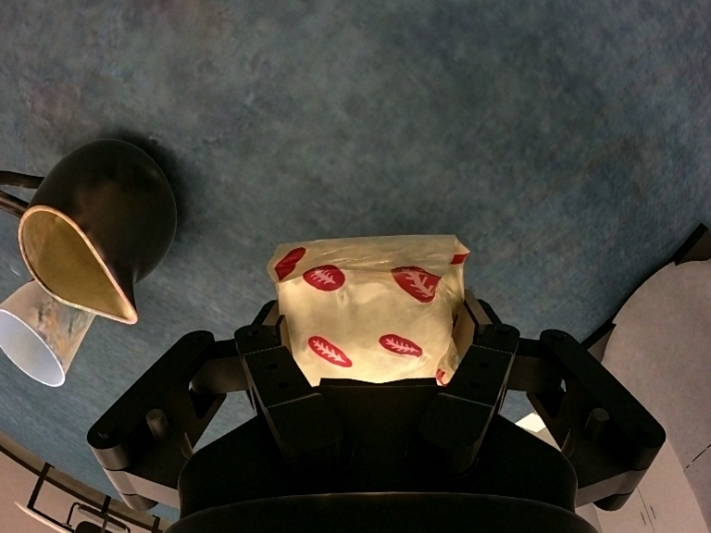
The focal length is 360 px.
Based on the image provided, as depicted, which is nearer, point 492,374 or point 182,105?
point 492,374

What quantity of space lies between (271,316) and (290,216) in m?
0.09

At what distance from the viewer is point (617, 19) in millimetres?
129

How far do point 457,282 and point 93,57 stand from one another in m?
0.23

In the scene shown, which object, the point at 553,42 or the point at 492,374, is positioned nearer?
the point at 492,374

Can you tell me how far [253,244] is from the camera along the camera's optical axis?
21.3 centimetres

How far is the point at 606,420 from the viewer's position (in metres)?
0.06

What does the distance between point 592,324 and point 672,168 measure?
147 millimetres

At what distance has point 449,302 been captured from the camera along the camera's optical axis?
0.13m

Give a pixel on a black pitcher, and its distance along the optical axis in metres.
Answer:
(81, 254), 0.186 metres

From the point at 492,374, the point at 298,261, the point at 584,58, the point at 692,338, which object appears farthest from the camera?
the point at 692,338

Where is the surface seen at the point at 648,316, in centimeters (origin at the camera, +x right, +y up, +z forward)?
(23.6, -4.1, 21.6)

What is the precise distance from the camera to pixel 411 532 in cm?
2.5

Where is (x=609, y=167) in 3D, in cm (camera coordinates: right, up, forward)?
(16.3, 6.3, 18.2)

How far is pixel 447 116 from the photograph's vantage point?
171 millimetres

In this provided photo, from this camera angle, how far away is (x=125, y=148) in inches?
6.12

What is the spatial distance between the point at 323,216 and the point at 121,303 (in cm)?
12.3

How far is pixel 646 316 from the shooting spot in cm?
21.8
